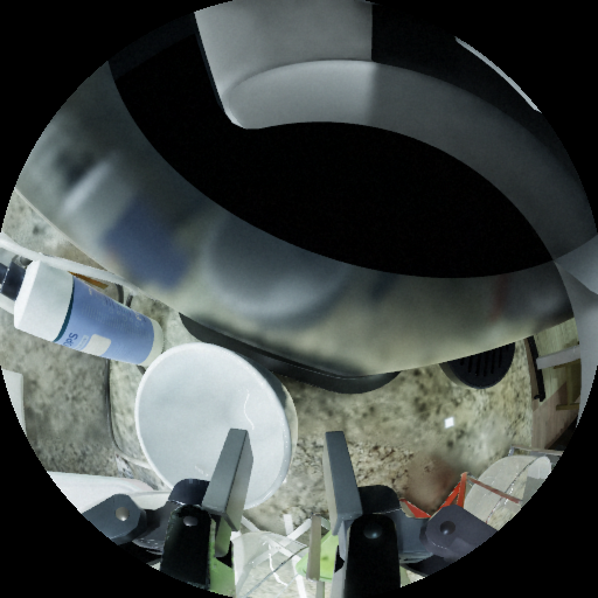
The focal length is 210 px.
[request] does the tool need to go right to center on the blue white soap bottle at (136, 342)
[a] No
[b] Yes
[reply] a
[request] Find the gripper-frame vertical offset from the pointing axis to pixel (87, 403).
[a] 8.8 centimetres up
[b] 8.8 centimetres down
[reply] b
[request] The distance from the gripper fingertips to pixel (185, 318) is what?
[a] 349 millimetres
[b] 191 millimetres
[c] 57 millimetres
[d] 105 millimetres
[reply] b
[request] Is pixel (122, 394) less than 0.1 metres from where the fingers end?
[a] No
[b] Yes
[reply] a
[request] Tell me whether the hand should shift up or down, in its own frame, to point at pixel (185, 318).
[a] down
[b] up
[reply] b
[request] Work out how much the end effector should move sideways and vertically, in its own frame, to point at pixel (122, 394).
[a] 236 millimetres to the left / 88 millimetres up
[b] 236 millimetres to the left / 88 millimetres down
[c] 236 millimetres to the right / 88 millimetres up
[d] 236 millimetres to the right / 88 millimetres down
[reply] b
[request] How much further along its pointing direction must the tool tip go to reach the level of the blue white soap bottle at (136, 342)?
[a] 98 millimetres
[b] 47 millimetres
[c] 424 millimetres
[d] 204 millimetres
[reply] a
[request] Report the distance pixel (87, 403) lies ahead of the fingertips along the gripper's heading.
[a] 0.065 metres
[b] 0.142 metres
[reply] a
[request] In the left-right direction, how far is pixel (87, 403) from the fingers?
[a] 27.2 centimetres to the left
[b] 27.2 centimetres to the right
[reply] a
